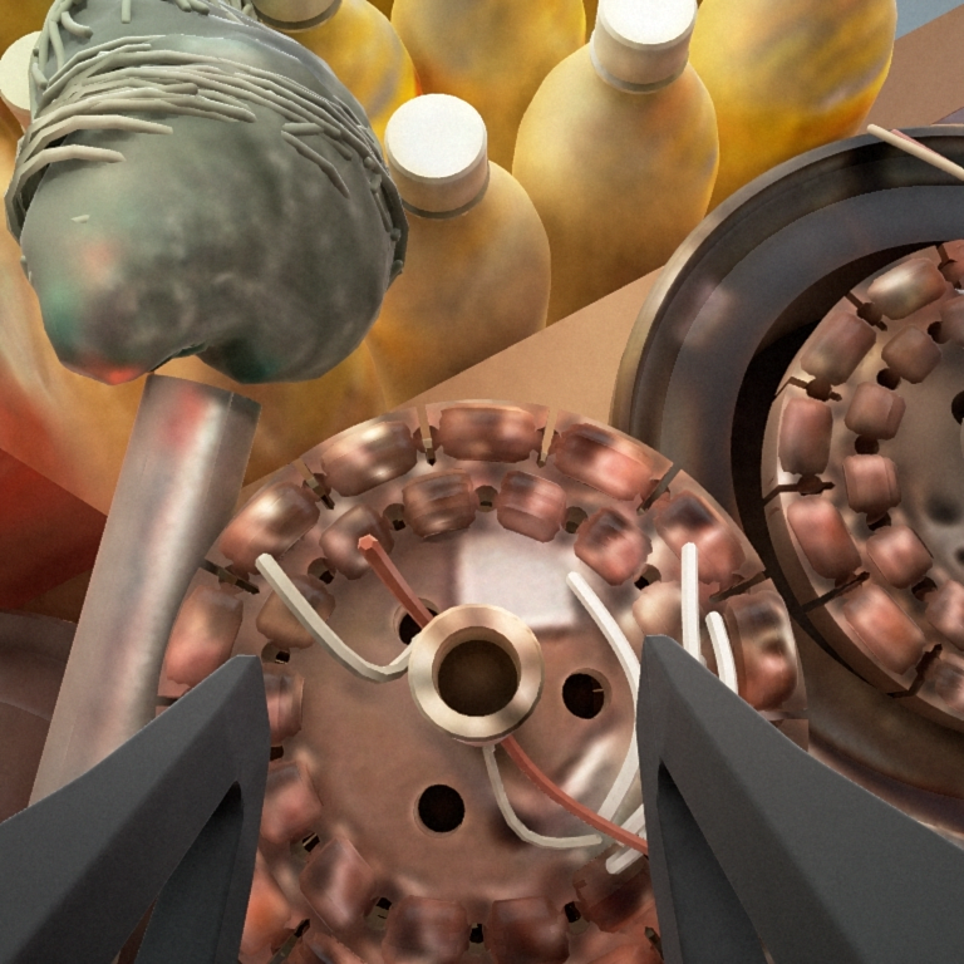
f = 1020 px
If the end effector wanted to touch the green headed pole near (264, 255), how should it shift along each of its own axes? Roughly is fine. Answer: Left 4 cm / up 2 cm / forward 11 cm.
How should the jaws travel relative to themselves to get to the point at (629, 73)? Roughly is fine. Answer: Right 5 cm / up 3 cm / forward 24 cm.
left or right of the gripper, the point at (561, 436)? Answer: Right.
Along the gripper's pointing direction, how far is the fingertip plane from the point at (561, 436)? Roughly is fine. Answer: 10 cm.
how far to the point at (467, 854) from the fingertips
Roughly is fine. Answer: 9 cm.
